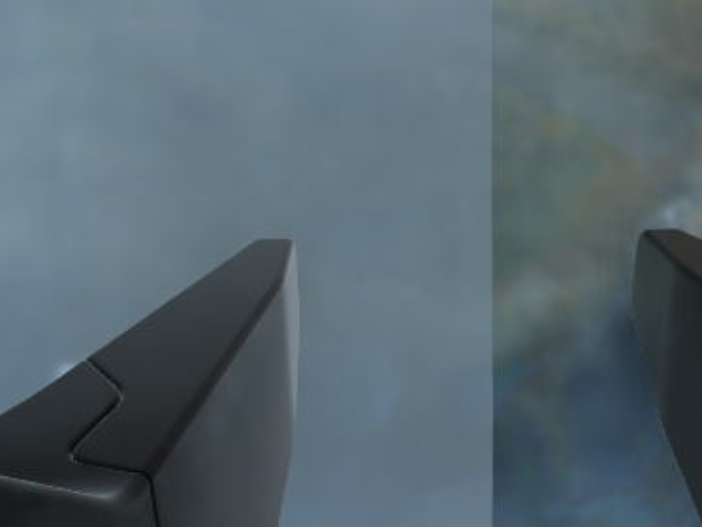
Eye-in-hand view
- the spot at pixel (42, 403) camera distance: 70 millimeters.
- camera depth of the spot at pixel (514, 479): 132 millimeters.
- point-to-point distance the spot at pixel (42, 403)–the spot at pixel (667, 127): 84 millimeters.
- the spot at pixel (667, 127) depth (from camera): 123 millimeters.
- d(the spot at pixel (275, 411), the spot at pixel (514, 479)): 50 millimeters.
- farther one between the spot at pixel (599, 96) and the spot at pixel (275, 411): The spot at pixel (599, 96).
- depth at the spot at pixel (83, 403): 69 millimeters.
